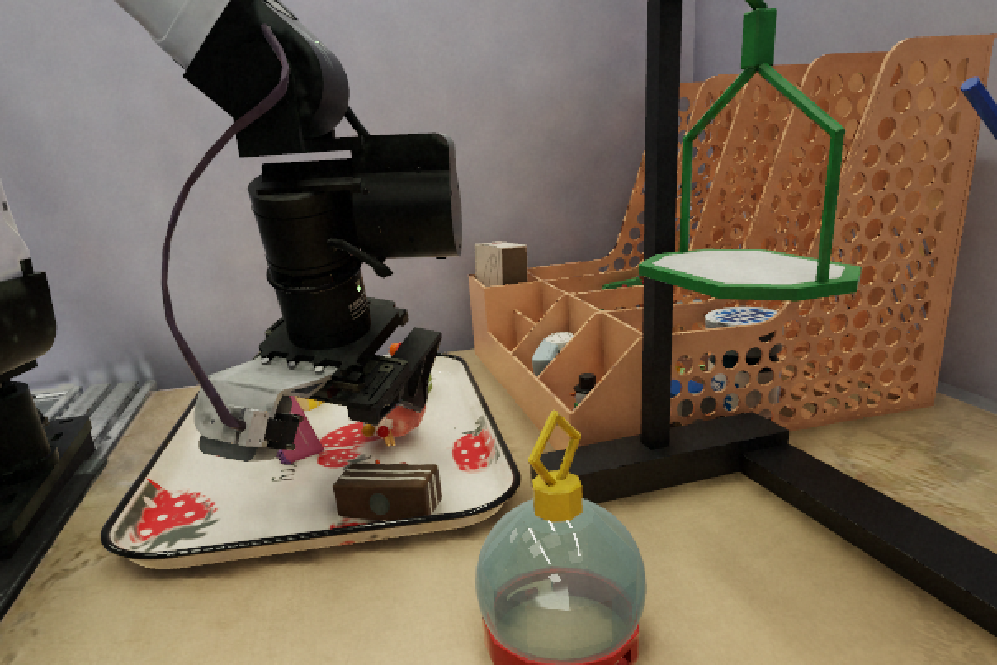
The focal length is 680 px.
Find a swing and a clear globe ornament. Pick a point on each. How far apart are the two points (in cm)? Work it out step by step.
Swing: at (779, 269), depth ≈ 33.5 cm
Clear globe ornament: at (548, 619), depth ≈ 28.3 cm
Difference in the image plane ≈ 19.4 cm
Depth difference = 33.5 − 28.3 = 5.2 cm
Total distance = √(difference in the image plane² + depth difference²) = √(19.4² + 5.2²) = 20.1 cm
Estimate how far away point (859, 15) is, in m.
0.667
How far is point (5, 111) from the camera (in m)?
0.679
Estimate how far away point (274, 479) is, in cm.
51.5
